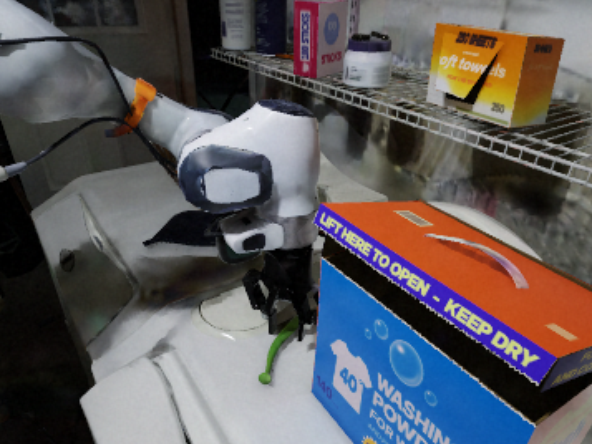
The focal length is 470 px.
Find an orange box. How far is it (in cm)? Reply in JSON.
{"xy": [498, 85], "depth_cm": 72.6}
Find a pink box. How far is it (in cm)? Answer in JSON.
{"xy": [319, 22], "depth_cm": 96.6}
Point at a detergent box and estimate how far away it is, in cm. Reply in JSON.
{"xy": [436, 370], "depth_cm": 43.6}
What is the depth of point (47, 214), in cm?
123.5
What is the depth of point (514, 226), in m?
1.105
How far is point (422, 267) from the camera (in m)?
0.414
